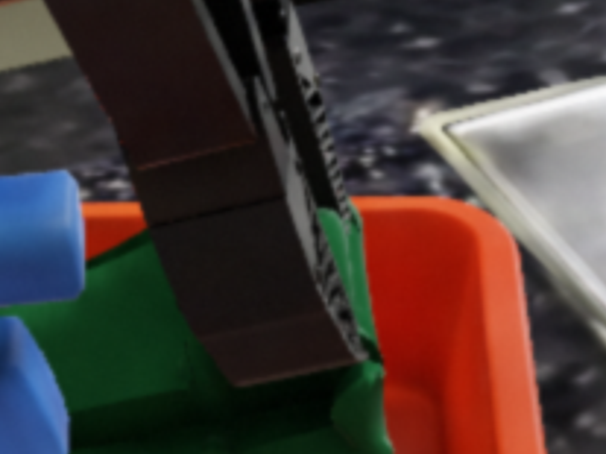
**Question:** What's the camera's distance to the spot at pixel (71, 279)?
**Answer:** around 167 mm

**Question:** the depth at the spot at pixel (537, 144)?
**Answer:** around 547 mm

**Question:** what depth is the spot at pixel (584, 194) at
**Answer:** around 520 mm

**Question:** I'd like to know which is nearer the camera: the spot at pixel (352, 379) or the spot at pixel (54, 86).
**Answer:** the spot at pixel (352, 379)

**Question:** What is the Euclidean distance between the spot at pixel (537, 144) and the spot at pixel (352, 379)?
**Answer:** around 260 mm

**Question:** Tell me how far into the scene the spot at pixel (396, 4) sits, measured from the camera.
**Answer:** around 637 mm

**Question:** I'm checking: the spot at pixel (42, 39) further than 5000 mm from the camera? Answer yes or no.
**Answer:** no

